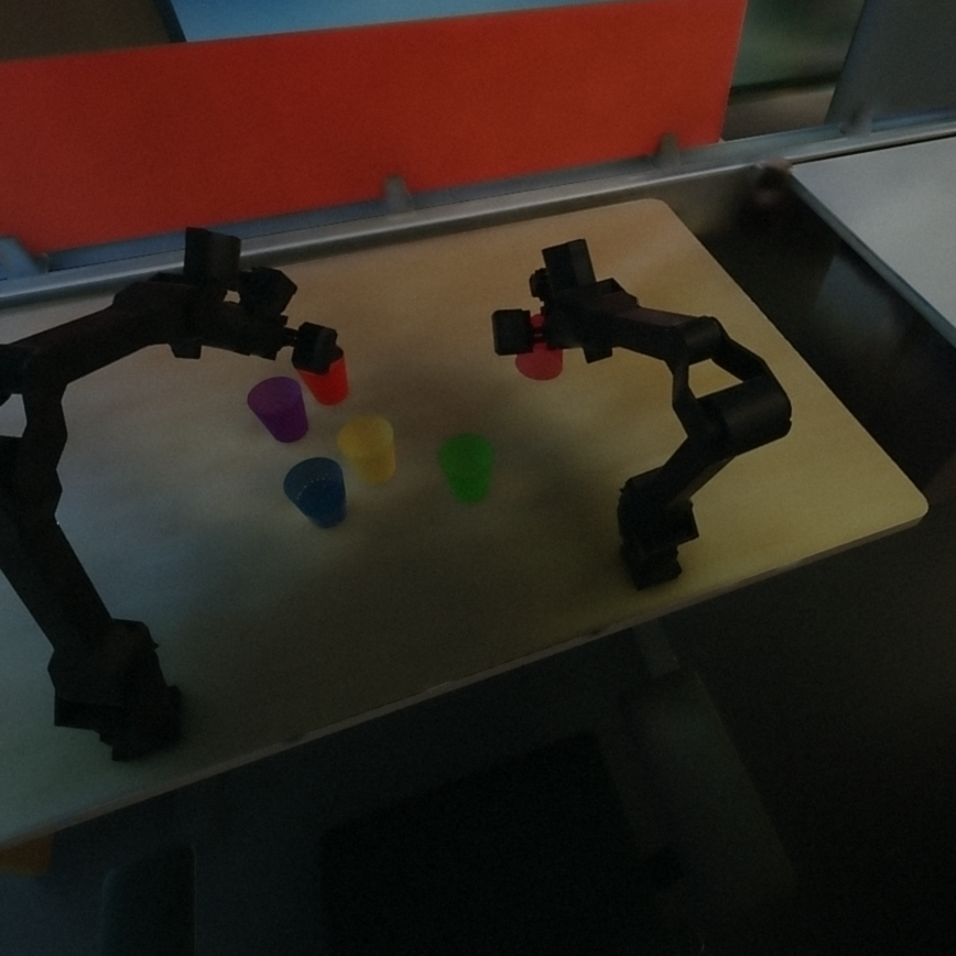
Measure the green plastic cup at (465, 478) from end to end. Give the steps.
Actual span ≈ 9.8 cm
Edge pixels: (465, 434), (465, 502)
Span in pixels = 502 − 434 = 68 px
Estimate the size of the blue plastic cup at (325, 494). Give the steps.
Actual span ≈ 9.8 cm
Edge pixels: (297, 463), (345, 517)
Span in pixels = √((345 − 297)² + (517 − 463)²) = 72 px
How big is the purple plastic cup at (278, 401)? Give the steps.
Actual span ≈ 9.9 cm
Edge pixels: (262, 381), (305, 434)
Span in pixels = √((305 − 262)² + (434 − 381)²) = 68 px
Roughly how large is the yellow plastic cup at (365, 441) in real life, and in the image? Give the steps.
Actual span ≈ 9.8 cm
Edge pixels: (364, 416), (368, 483)
Span in pixels = √((368 − 364)² + (483 − 416)²) = 67 px
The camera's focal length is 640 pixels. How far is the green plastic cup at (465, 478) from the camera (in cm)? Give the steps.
Distance = focal length × actual span ÷ span in pixels = 640 × 9.8 ÷ 68 = 92.2 cm
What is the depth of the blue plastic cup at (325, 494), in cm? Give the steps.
Distance = focal length × actual span ÷ span in pixels = 640 × 9.8 ÷ 72 = 87.1 cm
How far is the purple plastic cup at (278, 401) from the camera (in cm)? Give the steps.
Distance = focal length × actual span ÷ span in pixels = 640 × 9.9 ÷ 68 = 93.2 cm
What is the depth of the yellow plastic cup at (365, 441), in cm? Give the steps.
Distance = focal length × actual span ÷ span in pixels = 640 × 9.8 ÷ 67 = 93.6 cm
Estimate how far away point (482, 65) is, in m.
1.18
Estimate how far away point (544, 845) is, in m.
0.95
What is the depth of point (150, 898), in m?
0.66
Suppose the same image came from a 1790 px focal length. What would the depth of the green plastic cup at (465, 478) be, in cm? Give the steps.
Distance = focal length × actual span ÷ span in pixels = 1790 × 9.8 ÷ 68 = 258.0 cm
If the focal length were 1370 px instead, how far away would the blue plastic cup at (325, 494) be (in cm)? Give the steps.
Distance = focal length × actual span ÷ span in pixels = 1370 × 9.8 ÷ 72 = 186.5 cm
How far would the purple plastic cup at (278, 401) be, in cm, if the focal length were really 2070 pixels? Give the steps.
Distance = focal length × actual span ÷ span in pixels = 2070 × 9.9 ÷ 68 = 301.4 cm
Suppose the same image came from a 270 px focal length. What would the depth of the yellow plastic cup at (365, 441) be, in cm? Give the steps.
Distance = focal length × actual span ÷ span in pixels = 270 × 9.8 ÷ 67 = 39.5 cm
